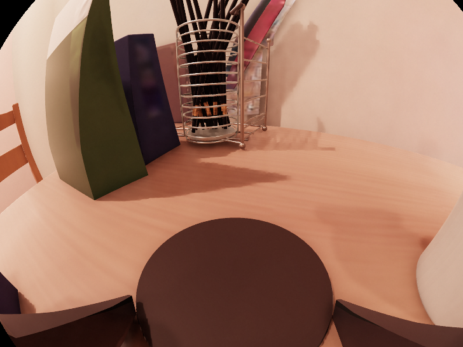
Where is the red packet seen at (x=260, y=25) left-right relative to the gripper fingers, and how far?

2.9 cm right

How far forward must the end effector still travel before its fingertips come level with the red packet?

approx. 14.4 cm

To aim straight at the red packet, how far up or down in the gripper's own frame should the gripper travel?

29.3 cm up

